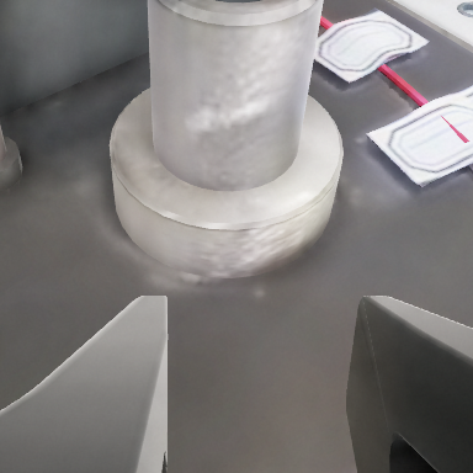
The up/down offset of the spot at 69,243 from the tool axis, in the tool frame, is 0.041 m down.
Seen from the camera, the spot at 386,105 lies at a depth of 0.221 m.
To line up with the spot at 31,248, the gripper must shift left.
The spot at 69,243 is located 0.117 m from the end effector's fingertips.
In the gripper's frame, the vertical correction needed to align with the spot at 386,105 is 0.019 m down.
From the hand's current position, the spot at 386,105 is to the right.
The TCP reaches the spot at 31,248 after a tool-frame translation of 0.044 m left, 0.042 m down and 0.102 m forward.
